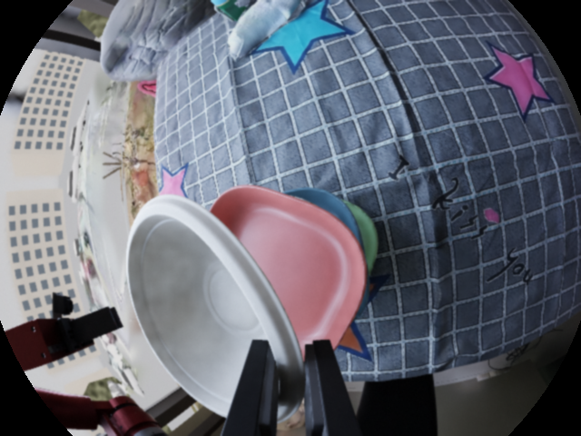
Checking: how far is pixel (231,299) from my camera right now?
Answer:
13 cm
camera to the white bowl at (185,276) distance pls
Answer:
14 cm
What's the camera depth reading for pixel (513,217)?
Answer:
16 cm
